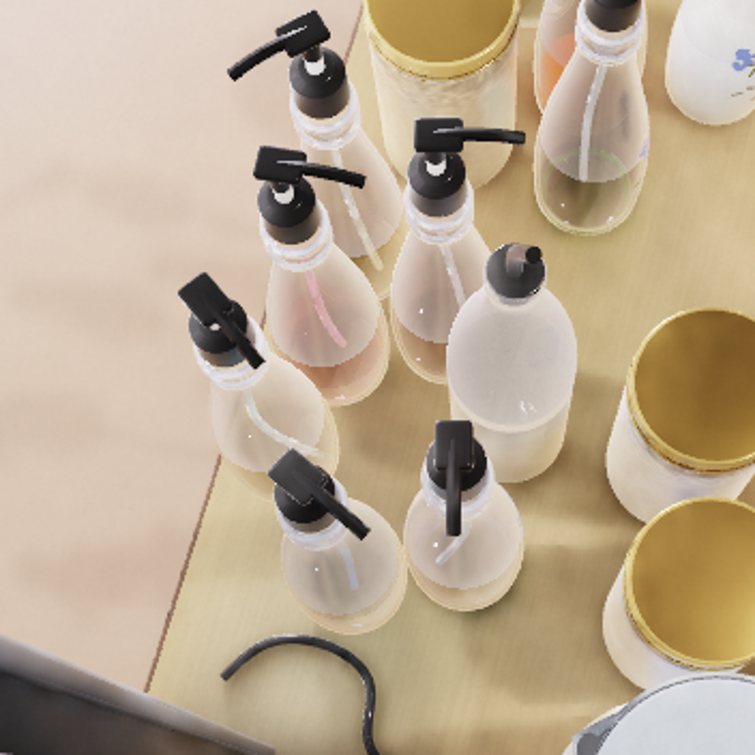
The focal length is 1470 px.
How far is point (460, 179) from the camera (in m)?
0.720
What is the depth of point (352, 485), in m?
0.947
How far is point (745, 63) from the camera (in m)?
0.913
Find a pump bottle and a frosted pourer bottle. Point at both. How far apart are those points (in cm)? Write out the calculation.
Pump bottle: pixel (337, 346), depth ≈ 85.1 cm
Frosted pourer bottle: pixel (526, 365), depth ≈ 74.6 cm
Gap in the image plane ≈ 10.6 cm
Depth gap = 85.1 - 74.6 = 10.5 cm
Distance = √(gap in the image plane² + depth gap²) = √(10.6² + 10.5²) = 14.9 cm
